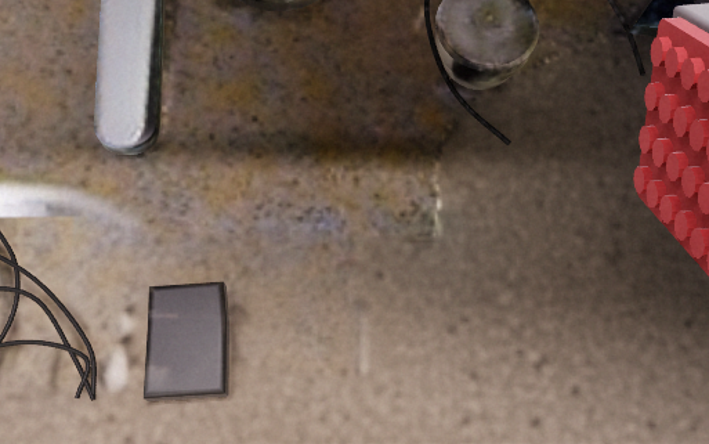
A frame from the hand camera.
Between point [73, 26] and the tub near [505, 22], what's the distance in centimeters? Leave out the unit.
52.3
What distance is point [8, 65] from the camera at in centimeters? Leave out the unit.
101.1
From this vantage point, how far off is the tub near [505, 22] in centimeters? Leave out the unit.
96.6
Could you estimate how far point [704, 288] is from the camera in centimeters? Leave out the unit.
93.7
